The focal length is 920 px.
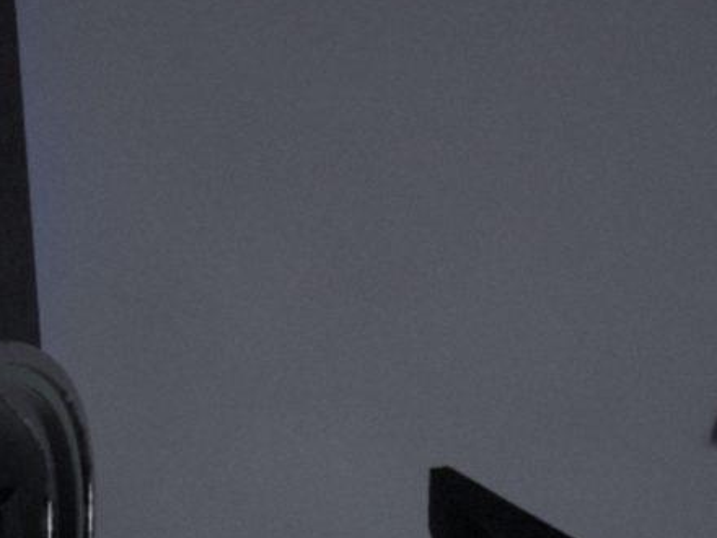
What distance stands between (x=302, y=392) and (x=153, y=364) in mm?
105

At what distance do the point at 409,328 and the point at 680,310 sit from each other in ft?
0.508

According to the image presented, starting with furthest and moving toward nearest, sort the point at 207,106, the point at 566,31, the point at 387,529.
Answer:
the point at 387,529
the point at 207,106
the point at 566,31

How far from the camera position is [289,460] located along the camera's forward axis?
64.9 cm

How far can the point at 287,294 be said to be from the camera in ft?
1.890

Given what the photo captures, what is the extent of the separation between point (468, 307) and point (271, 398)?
15.2 cm

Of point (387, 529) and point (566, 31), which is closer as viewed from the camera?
point (566, 31)

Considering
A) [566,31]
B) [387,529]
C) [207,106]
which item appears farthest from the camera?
[387,529]

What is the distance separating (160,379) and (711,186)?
1.186 ft

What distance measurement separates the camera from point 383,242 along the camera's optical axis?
0.549m

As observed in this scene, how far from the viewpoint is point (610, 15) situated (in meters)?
0.470

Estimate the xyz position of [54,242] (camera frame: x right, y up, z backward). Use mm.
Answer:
(-196, 18, -578)

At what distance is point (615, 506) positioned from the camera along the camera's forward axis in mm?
630

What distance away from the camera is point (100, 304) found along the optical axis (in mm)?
599

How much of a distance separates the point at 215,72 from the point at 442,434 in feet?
0.916

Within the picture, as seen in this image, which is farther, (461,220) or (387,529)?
(387,529)

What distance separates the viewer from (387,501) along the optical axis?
0.657 m

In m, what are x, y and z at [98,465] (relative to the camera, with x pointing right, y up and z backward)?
(-0.199, -0.150, -0.679)

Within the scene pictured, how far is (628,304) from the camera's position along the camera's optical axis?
1.804 feet

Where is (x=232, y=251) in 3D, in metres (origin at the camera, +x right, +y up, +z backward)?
(-0.078, 0.011, -0.565)

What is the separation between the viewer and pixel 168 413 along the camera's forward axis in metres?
0.641

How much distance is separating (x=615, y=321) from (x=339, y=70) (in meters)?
0.218
